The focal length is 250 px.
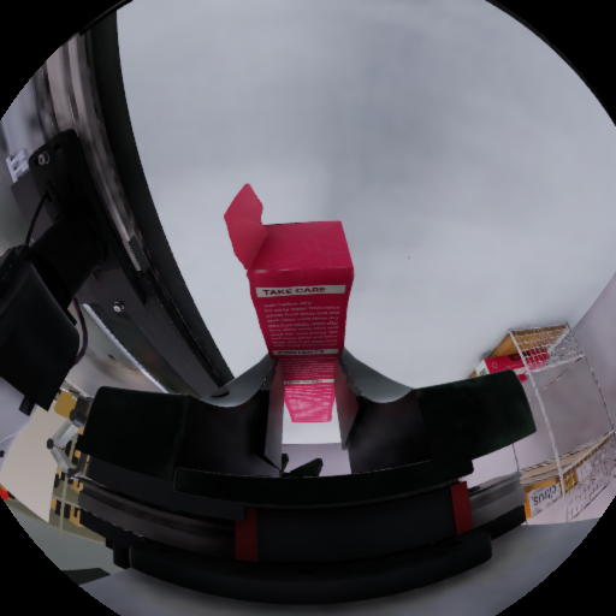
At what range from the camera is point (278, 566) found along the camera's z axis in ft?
0.067

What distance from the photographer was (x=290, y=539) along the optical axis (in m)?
0.021

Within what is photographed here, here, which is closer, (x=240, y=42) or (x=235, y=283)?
(x=240, y=42)

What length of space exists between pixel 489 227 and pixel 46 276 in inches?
14.58

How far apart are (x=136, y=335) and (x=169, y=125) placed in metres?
0.272

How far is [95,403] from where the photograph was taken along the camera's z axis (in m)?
0.030

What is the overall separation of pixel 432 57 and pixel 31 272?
28.0 cm

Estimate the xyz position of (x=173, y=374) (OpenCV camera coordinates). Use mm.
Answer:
(-229, 114, 371)

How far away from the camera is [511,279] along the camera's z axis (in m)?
0.227

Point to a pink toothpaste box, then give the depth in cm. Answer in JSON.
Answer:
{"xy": [301, 272], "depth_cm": 7.5}

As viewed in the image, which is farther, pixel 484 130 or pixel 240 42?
pixel 484 130

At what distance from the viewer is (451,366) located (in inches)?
14.87

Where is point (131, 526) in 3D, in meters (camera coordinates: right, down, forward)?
(-0.028, 0.035, 0.021)

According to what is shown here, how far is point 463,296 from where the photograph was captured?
0.249 m

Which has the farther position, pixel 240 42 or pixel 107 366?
pixel 107 366

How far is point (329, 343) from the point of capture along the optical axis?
0.339 feet

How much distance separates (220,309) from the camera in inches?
10.24

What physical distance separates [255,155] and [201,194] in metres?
0.052
